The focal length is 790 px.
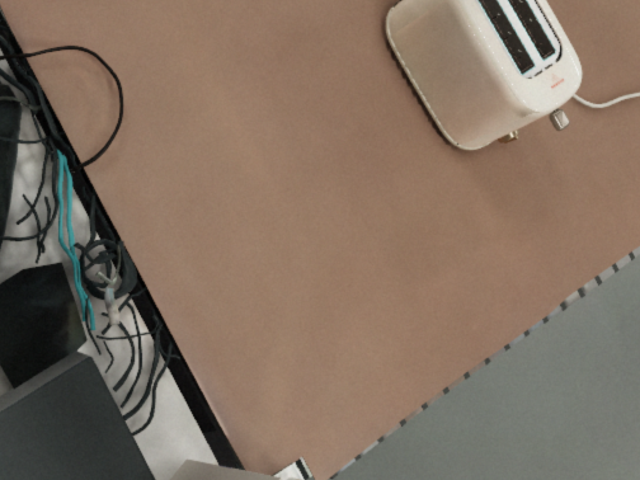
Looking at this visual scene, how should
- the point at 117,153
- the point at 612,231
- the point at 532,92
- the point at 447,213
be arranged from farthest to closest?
the point at 612,231
the point at 447,213
the point at 532,92
the point at 117,153

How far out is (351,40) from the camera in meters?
1.114

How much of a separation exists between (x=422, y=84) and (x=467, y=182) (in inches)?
6.12

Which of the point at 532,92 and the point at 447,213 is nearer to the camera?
the point at 532,92

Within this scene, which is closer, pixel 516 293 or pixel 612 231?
pixel 516 293

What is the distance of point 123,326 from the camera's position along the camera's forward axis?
904 millimetres

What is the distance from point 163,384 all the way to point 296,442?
18.3 centimetres

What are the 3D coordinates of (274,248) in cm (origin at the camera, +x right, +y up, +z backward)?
(-5.9, -1.1, -101.2)

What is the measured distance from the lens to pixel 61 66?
915 mm

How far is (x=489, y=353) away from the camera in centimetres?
114.1

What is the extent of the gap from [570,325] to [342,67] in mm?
1351

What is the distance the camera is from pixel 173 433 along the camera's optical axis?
937mm

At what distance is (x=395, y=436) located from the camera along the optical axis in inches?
75.32

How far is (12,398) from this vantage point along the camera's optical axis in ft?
2.560

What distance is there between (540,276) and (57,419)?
0.736m

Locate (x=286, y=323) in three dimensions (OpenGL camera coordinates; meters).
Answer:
(-0.044, -0.106, -1.004)

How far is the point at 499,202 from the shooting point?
1190 mm

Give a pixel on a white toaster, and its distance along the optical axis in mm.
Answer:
[445,42], 1056 mm
